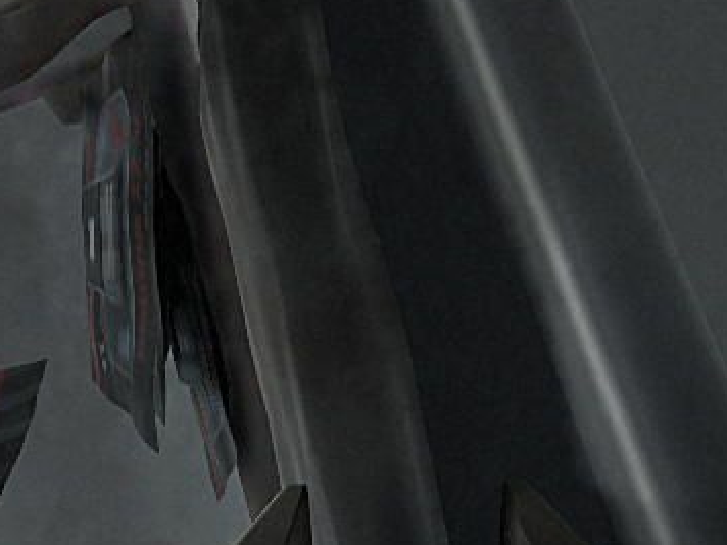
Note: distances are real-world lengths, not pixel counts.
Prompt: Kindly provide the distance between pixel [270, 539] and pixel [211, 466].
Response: 52.6 centimeters

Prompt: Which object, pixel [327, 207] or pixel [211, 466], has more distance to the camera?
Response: pixel [211, 466]

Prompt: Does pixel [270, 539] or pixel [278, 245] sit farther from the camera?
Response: pixel [278, 245]

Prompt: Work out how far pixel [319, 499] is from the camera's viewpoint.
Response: 14.5 centimeters

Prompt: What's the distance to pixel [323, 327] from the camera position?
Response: 12.8 centimeters

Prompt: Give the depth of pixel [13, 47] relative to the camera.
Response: 48.3 centimeters

